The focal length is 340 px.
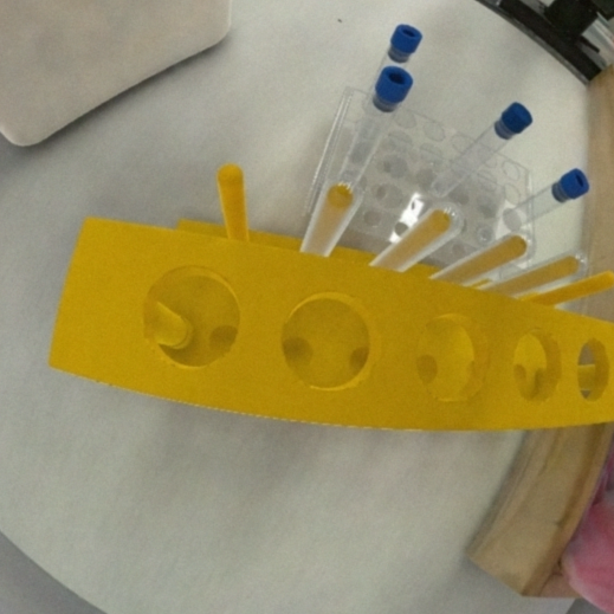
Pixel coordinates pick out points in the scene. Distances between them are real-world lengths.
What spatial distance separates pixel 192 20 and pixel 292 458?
0.880 ft

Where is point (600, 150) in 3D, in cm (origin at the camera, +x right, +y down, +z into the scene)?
(29.3, -15.5, 22.1)

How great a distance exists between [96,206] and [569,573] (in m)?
0.320

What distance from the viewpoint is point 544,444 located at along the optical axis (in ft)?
0.520

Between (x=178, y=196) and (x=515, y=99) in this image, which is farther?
(x=515, y=99)

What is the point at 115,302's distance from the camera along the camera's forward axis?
2.73 inches

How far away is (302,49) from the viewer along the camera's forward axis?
205mm

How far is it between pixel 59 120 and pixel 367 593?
1.143 feet

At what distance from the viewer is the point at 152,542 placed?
0.453 feet

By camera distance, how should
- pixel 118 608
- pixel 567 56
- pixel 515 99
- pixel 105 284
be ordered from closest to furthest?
pixel 105 284, pixel 118 608, pixel 515 99, pixel 567 56

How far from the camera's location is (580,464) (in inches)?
4.94

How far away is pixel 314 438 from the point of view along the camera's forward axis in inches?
6.35

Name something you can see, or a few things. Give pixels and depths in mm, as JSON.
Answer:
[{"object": "clear tube", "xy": [374, 123], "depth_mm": 123}, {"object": "blue cap", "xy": [577, 182], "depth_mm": 108}, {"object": "yellow test tube rack", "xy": [447, 353], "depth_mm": 162}]

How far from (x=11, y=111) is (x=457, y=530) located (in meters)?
0.368

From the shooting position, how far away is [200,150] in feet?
0.586

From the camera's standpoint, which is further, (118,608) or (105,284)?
(118,608)

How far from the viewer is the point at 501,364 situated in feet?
0.264

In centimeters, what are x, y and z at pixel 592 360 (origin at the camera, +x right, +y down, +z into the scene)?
(17.6, 3.5, 15.5)
